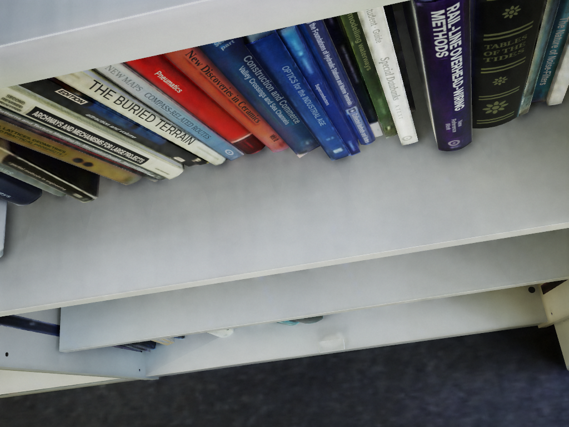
estimated depth of the dark purple book located at [444, 96] ... 46 centimetres.
nearest pick (the blue book located at [298, 90], the white book located at [374, 16]) ... The white book.
nearer item, the point at [544, 378] vs the point at [304, 288] ... The point at [304, 288].
range to the point at [303, 417] ... 125 centimetres.
the point at [423, 189] depth (from camera) ... 56 centimetres.
the point at [309, 114] camera range ... 49 centimetres.
Euclidean distance the white book located at [374, 16] to the point at [465, 361] ... 106 centimetres.
nearer of the point at [449, 249] and the point at [465, 361] ... The point at [449, 249].
